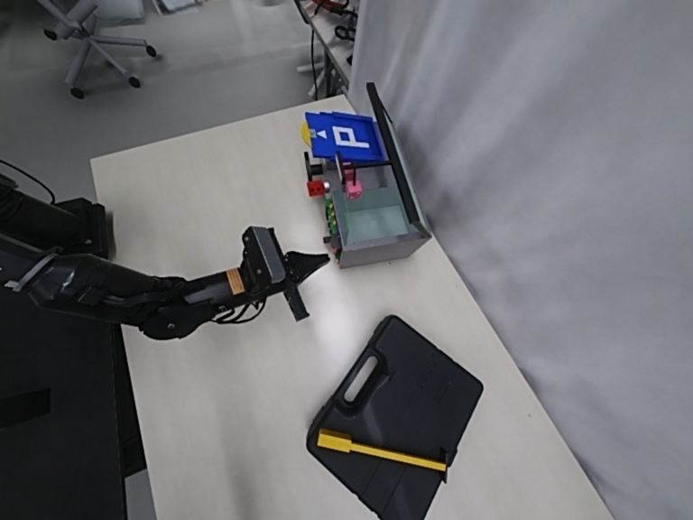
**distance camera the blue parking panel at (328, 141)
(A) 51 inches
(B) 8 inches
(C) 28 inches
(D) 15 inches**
D

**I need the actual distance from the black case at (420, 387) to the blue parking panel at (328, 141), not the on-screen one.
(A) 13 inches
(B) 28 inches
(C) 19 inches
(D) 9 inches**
C

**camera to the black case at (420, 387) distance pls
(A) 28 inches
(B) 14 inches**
B

